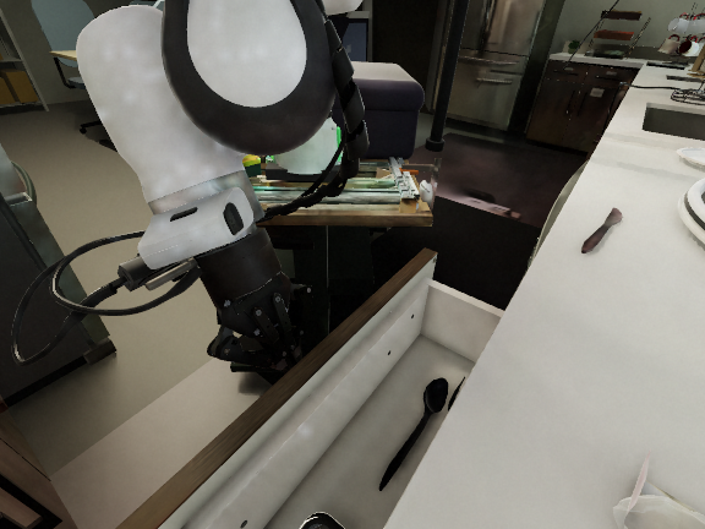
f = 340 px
Depth of the surface at (28, 426) from the viewer?
A. 65 cm B. 186 cm C. 110 cm D. 38 cm
Answer: C
Looking at this photo, is the surface at (102, 258) or the surface at (315, 38) farther from where the picture was taken?
A. the surface at (315, 38) B. the surface at (102, 258)
Answer: B
How far is the surface at (373, 349) from me, looking through this camera?
A. 34 cm B. 24 cm
Answer: A
